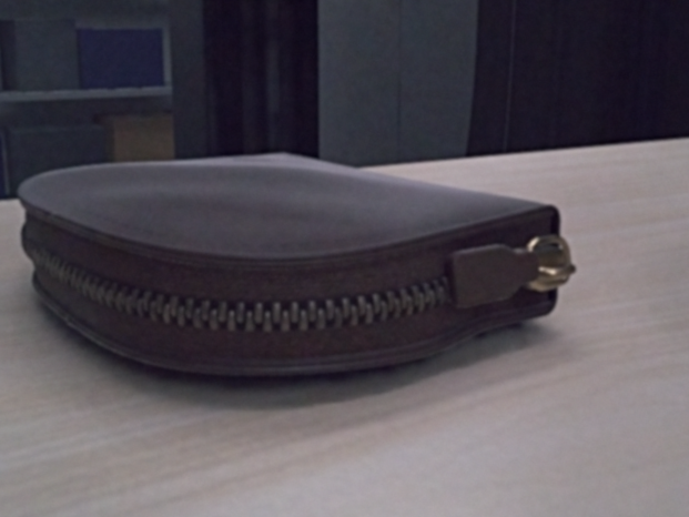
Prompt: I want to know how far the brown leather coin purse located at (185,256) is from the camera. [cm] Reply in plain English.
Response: The depth is 13.8 centimeters.

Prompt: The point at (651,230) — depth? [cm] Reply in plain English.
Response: That's 26.9 centimeters.

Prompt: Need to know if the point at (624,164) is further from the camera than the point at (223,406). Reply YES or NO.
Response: YES

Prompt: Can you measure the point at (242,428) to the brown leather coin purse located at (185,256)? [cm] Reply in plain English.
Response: My estimate is 2.8 centimeters.

